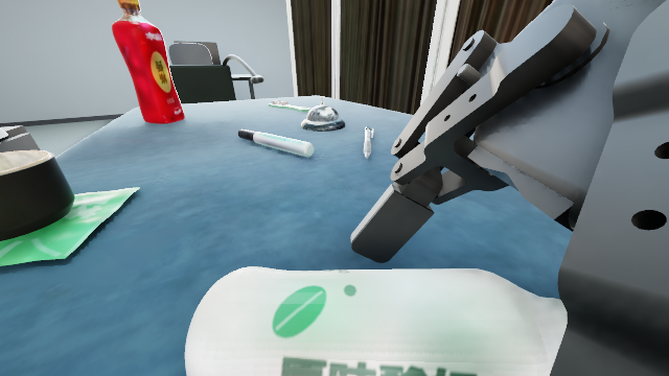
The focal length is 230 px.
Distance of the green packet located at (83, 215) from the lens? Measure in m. 0.168 m
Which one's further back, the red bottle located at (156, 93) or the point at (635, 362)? the red bottle located at (156, 93)
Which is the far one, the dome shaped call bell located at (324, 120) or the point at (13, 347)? the dome shaped call bell located at (324, 120)
